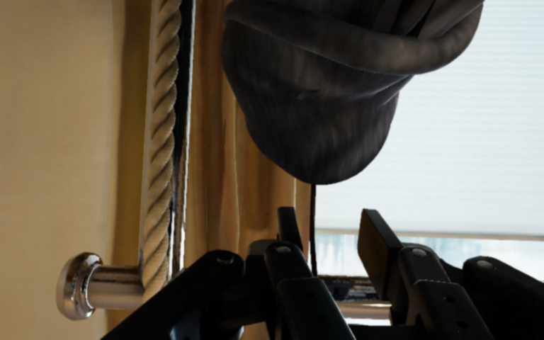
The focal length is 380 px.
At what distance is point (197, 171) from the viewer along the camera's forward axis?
983 mm

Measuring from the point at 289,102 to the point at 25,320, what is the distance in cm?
135.1

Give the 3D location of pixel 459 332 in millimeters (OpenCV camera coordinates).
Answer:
(40, 35, 82)

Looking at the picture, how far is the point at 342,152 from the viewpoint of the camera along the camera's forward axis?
0.153 m

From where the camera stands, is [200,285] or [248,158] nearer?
[200,285]

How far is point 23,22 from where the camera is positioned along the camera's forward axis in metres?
1.224

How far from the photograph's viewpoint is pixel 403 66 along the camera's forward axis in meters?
0.110

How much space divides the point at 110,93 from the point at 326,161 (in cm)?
119.1

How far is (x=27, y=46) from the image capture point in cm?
121.9

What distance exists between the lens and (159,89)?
0.180 metres

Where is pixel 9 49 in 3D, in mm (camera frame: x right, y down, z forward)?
(-835, -384, 1220)

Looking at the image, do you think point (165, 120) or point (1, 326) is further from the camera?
point (1, 326)

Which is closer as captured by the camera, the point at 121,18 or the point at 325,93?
the point at 325,93

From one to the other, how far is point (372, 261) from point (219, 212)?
773 mm

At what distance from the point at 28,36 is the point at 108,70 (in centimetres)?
28.6

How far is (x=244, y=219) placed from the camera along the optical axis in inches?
40.65

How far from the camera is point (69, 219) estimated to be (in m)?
1.176
